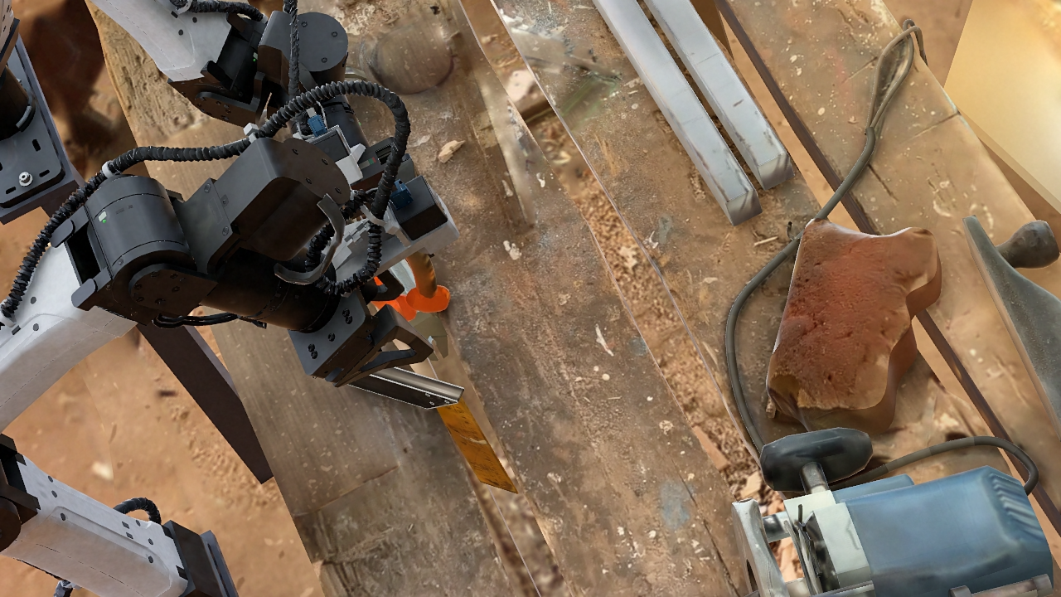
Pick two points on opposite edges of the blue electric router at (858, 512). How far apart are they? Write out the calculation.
Physical size ≈ 22.7 cm
Opposite edges: (731, 512), (1034, 512)
Apparent size = 1034 − 731 = 303 px
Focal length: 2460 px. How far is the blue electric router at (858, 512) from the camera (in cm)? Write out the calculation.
Depth = focal length × physical size / apparent size = 2460 × 22.7 / 303 = 184.3 cm
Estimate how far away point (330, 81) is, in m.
2.06
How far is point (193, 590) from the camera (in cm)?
187.2
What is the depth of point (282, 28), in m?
2.05
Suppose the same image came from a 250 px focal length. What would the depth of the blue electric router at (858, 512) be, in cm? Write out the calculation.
Depth = focal length × physical size / apparent size = 250 × 22.7 / 303 = 18.7 cm
